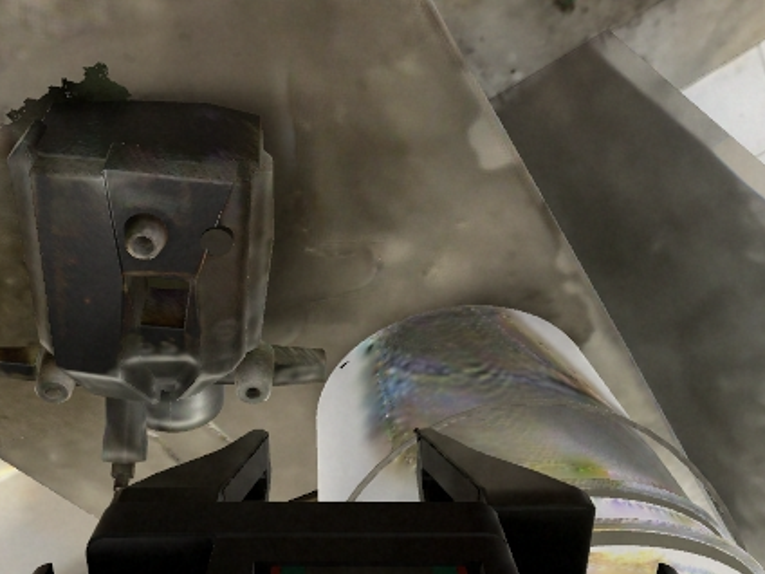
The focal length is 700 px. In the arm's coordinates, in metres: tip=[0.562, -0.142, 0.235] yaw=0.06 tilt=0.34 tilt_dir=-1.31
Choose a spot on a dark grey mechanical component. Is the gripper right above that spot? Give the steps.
Dark grey mechanical component: pixel (154, 215)
Where the gripper would land: (315, 186)
Gap right in the picture ≈ -0.060 m
Gap up in the picture ≈ 0.026 m (as if seen from straight overhead; perspective puts the point's pixel below the landing spot)
Picture right, in the arm's axes = (cos(yaw), sin(yaw)) = (cos(0.06), sin(0.06)) = (0.998, 0.060)
Picture up, in the arm's axes = (-sin(yaw), cos(yaw)) = (-0.060, 0.998)
Move = gap right * picture right + gap up * picture up = -0.060 * (0.998, 0.060) + 0.026 * (-0.060, 0.998) = (-0.061, 0.022) m
Target = tip + move = (0.562, -0.142) + (-0.061, 0.022) = (0.501, -0.120) m
Length of the move = sqrt((-0.061)^2 + 0.022^2) = 0.065 m
Lined up (within 0.02 m)? 0.065 >= 0.02, so no
